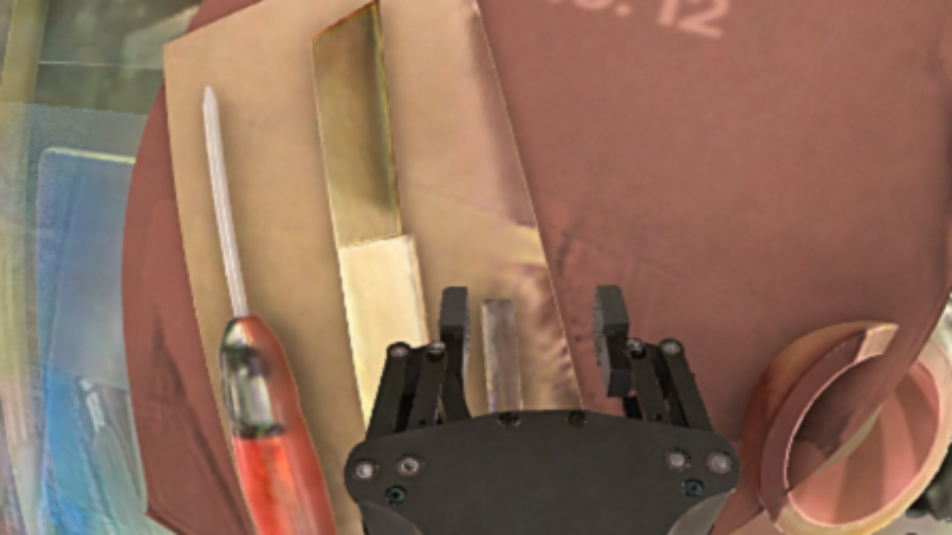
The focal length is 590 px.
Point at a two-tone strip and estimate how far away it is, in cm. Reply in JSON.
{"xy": [377, 289], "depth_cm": 22.5}
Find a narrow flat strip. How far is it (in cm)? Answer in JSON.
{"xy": [491, 325], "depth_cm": 22.3}
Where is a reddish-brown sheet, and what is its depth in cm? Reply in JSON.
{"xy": [721, 132], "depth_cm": 22.1}
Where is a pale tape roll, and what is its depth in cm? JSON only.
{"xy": [846, 510], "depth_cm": 20.4}
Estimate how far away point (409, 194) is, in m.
0.226
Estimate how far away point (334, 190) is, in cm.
22.2
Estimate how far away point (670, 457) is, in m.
0.123
